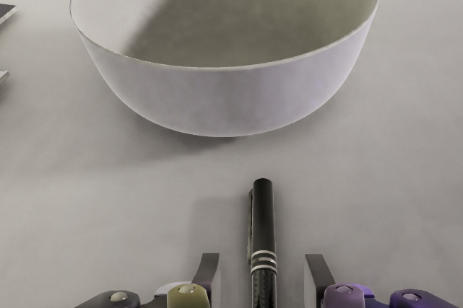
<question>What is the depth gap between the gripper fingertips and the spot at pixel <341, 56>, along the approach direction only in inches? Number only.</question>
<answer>2</answer>
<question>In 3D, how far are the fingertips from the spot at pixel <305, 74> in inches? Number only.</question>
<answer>4</answer>
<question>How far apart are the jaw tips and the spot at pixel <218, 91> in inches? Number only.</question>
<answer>3</answer>
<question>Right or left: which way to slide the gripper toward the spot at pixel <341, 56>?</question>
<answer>right</answer>
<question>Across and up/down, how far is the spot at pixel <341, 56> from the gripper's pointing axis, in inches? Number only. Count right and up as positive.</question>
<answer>2, 4</answer>
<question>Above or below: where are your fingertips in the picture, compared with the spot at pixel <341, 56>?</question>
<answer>below</answer>
